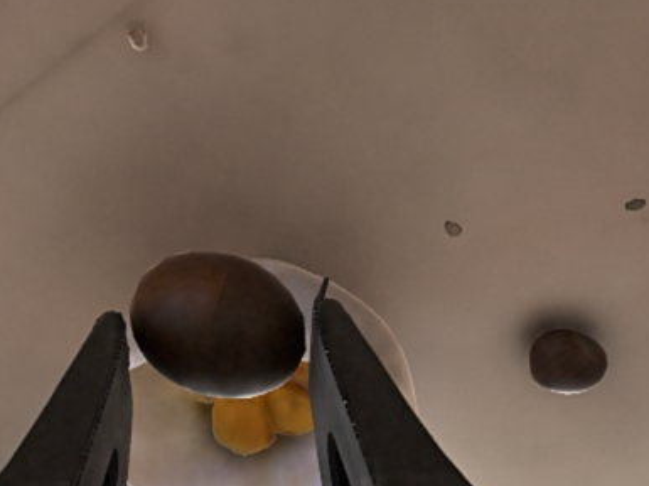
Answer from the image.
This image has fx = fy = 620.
depth reading for pixel column 199, row 286 - 9 centimeters
the brown chestnut at column 250, row 328 or pixel column 115, row 26 farther away - Pixel column 115, row 26
the yellow kernel at column 231, row 431 observed depth - 26 centimeters
measured depth of pixel column 289, row 88 - 20 centimeters
closer one (pixel column 233, row 103, pixel column 51, row 424) - Pixel column 51, row 424
